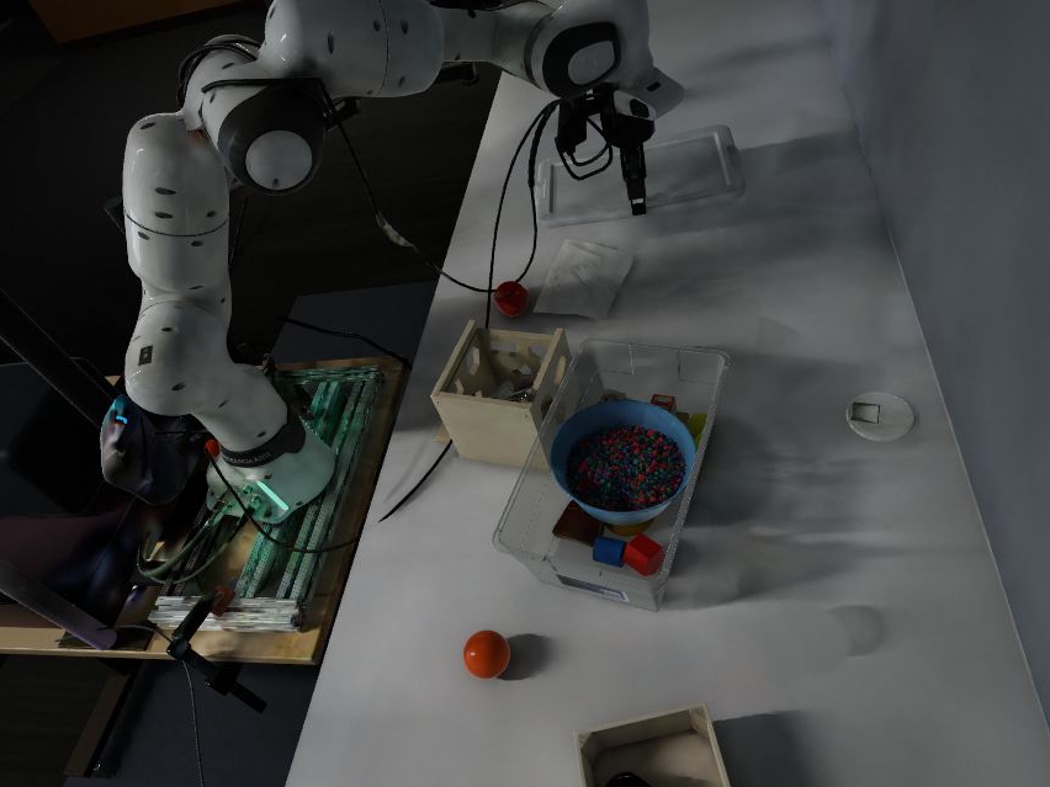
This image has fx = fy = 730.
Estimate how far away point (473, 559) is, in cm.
93.2
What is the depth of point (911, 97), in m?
0.976
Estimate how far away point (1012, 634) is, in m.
0.727
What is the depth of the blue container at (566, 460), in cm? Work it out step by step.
Real size ~ 16.6 cm
Edges: (578, 502), (669, 411)
Size in pixels = sqrt((669 - 578)**2 + (502 - 411)**2) = 129 px
Distance from the camera = focal length * real size / size in pixels = 730 * 16.6 / 129 = 93.9 cm
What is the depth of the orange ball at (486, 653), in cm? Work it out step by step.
Real size ~ 5.1 cm
Edges: (486, 629), (486, 678)
Size in pixels = 678 - 629 = 49 px
Distance from the camera = focal length * real size / size in pixels = 730 * 5.1 / 49 = 76.0 cm
